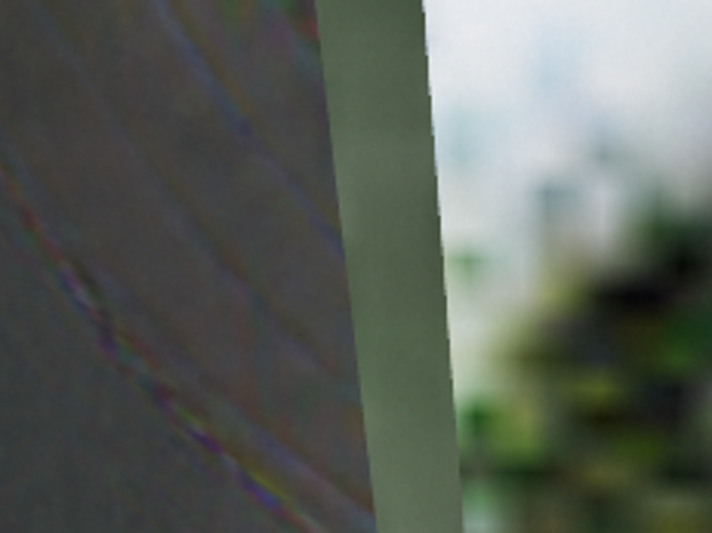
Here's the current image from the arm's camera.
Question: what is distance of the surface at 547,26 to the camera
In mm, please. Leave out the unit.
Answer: 43

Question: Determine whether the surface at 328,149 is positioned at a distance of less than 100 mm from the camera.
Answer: No

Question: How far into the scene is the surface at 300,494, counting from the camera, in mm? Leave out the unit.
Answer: 336

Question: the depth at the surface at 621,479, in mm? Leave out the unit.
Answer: 52

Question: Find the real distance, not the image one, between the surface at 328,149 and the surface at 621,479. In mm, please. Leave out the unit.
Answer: 259

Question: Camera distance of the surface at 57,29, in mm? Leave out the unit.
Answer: 301

